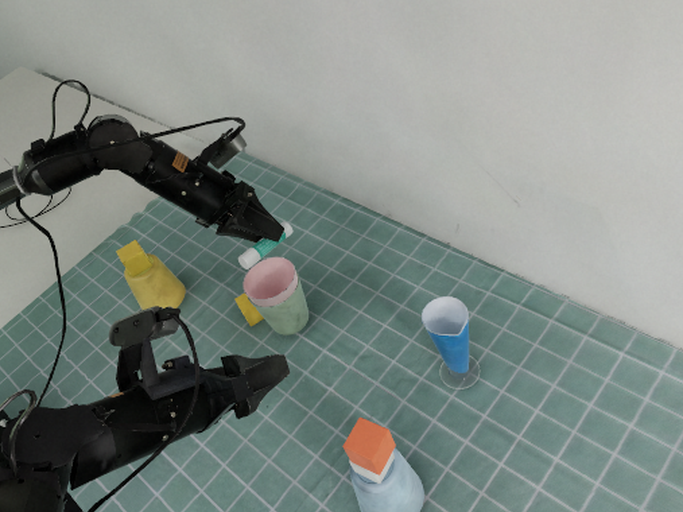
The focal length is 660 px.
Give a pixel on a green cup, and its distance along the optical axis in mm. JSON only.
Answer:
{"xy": [286, 320], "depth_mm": 932}

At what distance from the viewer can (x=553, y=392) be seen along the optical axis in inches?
31.64

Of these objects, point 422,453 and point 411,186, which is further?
point 411,186

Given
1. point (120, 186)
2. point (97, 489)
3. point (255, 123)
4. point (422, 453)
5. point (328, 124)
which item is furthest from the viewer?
point (120, 186)

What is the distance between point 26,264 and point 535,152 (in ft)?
3.37

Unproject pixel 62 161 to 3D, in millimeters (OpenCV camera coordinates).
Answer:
(-311, -107, 733)

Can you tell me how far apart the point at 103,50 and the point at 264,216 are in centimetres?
90.5

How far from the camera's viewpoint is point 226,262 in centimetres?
110.9

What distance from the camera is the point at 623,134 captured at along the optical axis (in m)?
0.63

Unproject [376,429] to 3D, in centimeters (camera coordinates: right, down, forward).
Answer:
(3.5, 17.2, 67.2)

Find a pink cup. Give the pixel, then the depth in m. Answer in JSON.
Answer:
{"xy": [257, 280], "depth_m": 0.951}

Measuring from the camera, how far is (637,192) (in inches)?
26.34

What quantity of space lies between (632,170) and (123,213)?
1.00m

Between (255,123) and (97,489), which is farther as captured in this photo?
(255,123)

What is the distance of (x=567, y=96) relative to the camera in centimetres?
64.3

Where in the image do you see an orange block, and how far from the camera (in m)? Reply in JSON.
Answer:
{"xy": [376, 438], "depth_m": 0.666}

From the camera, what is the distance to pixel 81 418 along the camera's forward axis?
0.52m

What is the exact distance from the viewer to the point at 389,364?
2.922 feet

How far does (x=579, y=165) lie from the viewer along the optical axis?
27.51 inches

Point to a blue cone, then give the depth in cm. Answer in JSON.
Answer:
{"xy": [464, 369], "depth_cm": 82.9}

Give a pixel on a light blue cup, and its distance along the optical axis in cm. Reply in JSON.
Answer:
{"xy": [391, 500], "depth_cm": 71.3}

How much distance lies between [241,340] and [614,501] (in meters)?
0.53
